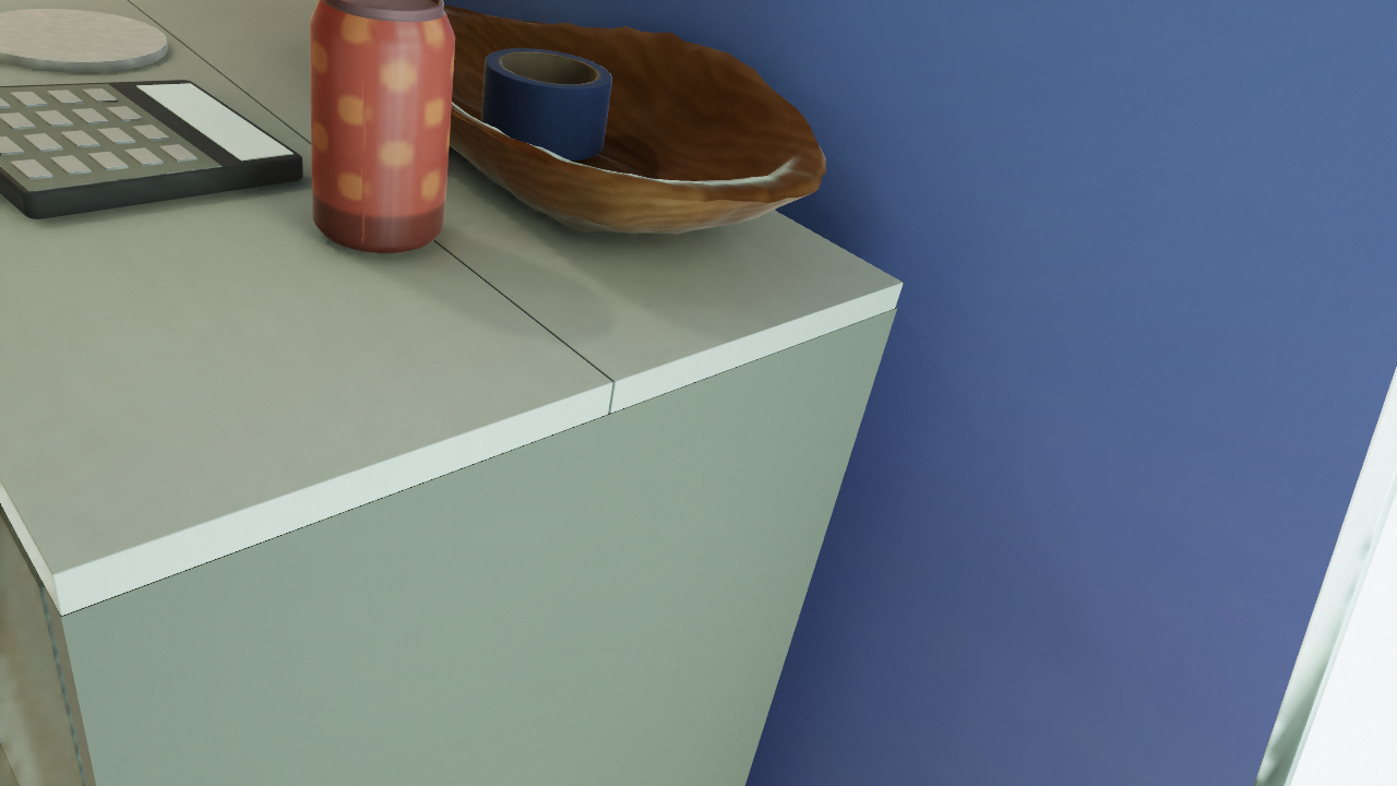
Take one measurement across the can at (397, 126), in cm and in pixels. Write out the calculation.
Real span ≈ 6.5 cm
Edge pixels: (311, 126), (450, 126)
Apparent span = 450 - 311 = 139 px
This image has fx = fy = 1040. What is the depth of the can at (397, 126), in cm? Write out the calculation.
Depth = focal length * real span / apparent span = 1040 * 6.5 / 139 = 48.6 cm
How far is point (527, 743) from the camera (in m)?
0.578
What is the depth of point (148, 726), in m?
0.377
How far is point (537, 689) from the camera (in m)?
0.556
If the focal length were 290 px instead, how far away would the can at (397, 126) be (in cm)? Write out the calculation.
Depth = focal length * real span / apparent span = 290 * 6.5 / 139 = 13.6 cm
